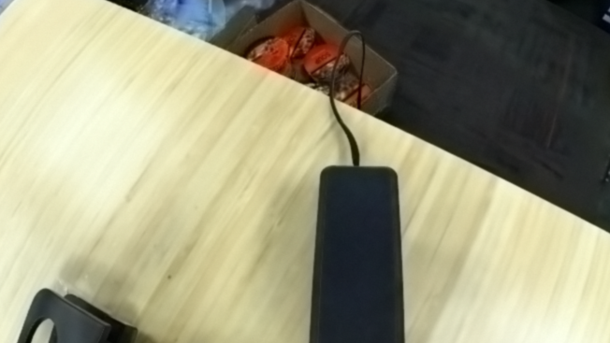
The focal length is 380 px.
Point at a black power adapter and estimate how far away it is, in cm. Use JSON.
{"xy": [372, 289], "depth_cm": 11.6}
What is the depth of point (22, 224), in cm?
19.2
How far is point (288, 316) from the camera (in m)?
0.178
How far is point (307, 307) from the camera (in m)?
0.180
